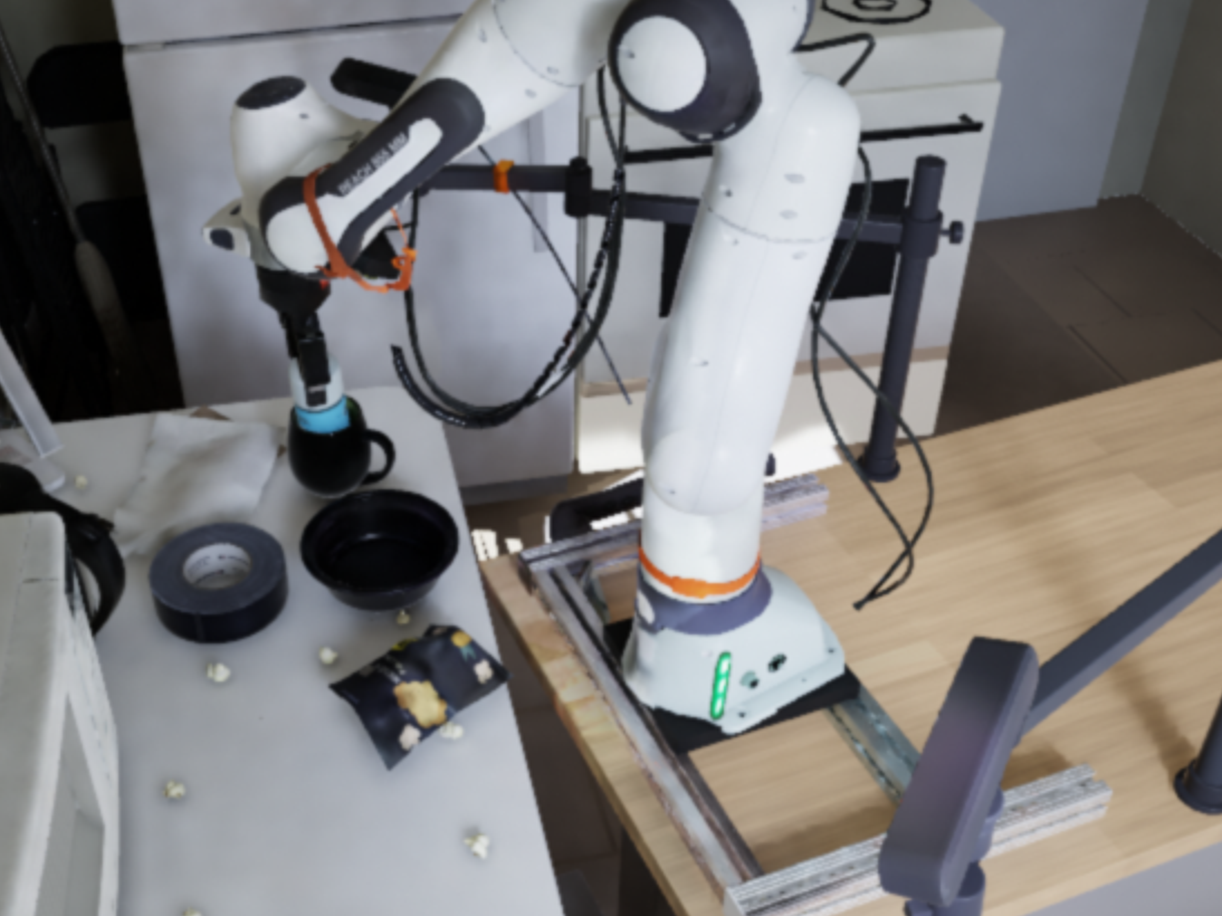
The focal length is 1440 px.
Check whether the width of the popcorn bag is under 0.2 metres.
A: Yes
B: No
A
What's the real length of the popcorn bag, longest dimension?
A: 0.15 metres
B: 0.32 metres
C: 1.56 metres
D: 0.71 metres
A
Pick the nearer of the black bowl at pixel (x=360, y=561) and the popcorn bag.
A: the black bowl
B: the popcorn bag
B
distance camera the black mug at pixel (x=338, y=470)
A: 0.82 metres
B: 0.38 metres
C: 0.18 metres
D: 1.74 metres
D
